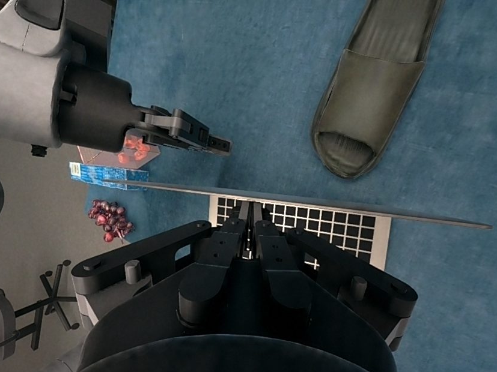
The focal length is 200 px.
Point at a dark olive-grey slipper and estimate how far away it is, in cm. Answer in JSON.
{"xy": [380, 68], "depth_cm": 22.6}
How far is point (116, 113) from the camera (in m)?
0.182
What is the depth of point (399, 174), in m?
0.285
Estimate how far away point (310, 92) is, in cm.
32.4
